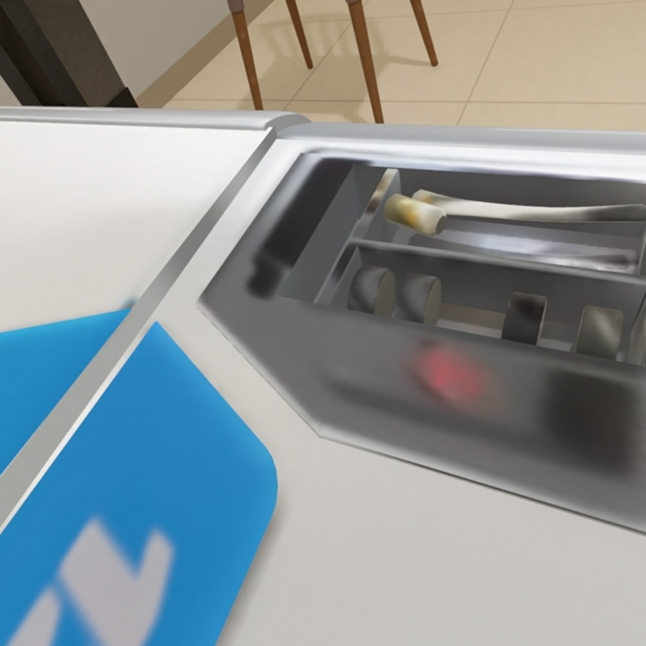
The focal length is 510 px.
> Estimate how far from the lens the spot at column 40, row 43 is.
647 mm, roughly.
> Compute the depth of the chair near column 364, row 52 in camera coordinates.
Estimated at 1362 mm.
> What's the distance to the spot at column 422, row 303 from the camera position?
Maybe 130 mm.
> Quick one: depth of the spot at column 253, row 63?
1541 mm.
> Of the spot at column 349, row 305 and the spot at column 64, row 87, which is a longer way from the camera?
The spot at column 64, row 87.
